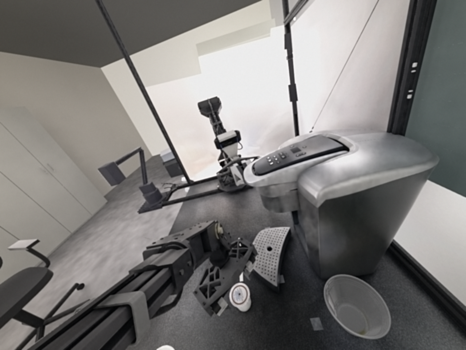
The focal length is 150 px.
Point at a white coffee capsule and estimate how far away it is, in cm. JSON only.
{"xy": [238, 300], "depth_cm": 37.1}
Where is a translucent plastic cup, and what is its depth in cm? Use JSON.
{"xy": [345, 302], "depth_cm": 34.4}
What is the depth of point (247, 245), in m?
0.354
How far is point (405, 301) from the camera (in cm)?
32.0
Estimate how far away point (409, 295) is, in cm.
32.7
